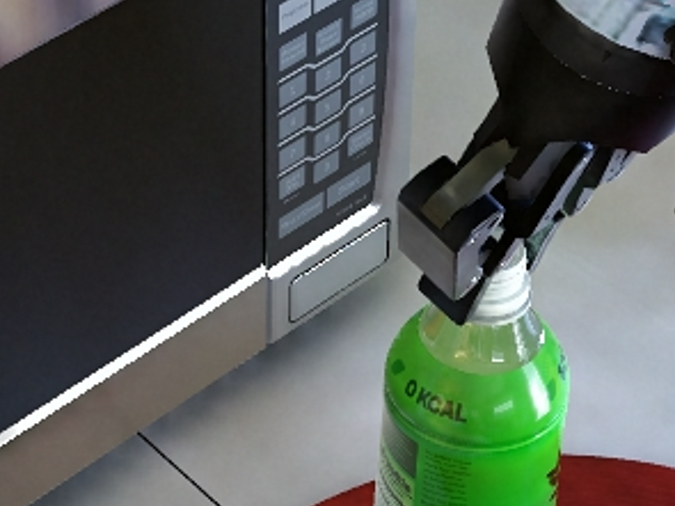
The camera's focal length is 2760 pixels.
I'm trying to tell which is farther from the camera, the green drink bottle at (472, 449) or point (646, 35).
Answer: The green drink bottle at (472, 449) is more distant.
200 centimeters — is point (634, 472) closer than that to the camera?
Answer: yes
Work out which of point (426, 257) and point (353, 156) is closer to the camera.
Answer: The nearer one is point (426, 257).
Camera-to-point (28, 463) range (centimetres)?
Answer: 115.7 centimeters from the camera.
Are the camera and point (401, 362) separated by more than 57 centimeters?
Answer: yes
How far into the scene is point (282, 269), counting from the camera (centimetres)?
Answer: 122.5 centimeters or so.
